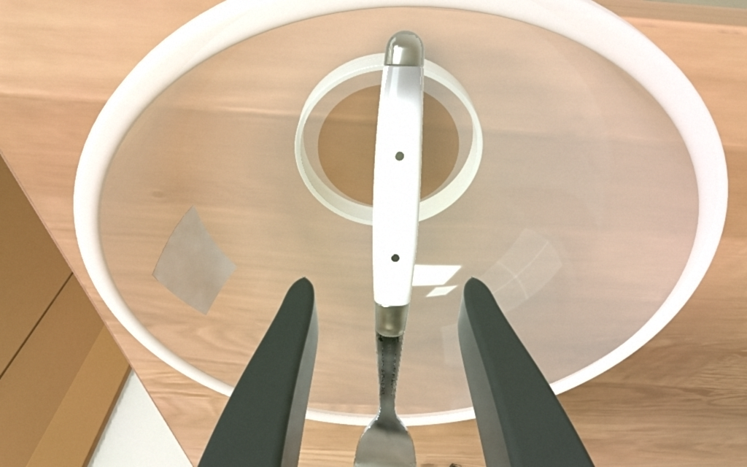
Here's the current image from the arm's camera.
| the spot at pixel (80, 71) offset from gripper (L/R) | 11.3 cm left |
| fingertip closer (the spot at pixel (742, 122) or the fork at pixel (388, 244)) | The fork |
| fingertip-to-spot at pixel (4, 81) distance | 16.6 cm |
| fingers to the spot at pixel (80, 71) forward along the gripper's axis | 7.1 cm |
